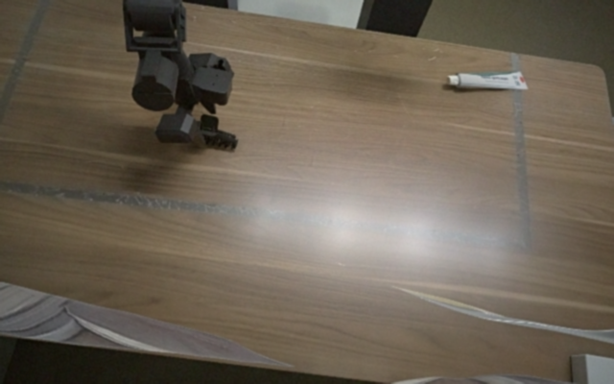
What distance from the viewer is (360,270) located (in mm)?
825

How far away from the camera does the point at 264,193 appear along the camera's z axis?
86.5 centimetres

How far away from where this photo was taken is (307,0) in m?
1.710

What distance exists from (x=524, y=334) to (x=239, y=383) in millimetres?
1009

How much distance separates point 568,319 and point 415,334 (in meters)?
0.284

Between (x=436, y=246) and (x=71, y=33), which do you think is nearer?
(x=436, y=246)

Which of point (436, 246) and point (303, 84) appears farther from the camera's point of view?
point (303, 84)

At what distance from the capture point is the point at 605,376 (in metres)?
0.748

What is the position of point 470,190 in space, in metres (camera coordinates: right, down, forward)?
(0.321, -0.003, 0.907)

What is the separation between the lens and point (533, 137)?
968mm

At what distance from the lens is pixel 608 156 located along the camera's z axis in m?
0.967

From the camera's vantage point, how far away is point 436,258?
0.847 metres

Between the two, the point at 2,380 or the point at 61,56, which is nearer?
the point at 61,56

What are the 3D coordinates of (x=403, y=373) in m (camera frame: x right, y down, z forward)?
(0.160, 0.301, 0.765)

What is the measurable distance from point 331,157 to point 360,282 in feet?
0.816

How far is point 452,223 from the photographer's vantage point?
2.875 feet

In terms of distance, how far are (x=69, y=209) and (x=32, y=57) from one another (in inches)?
13.78

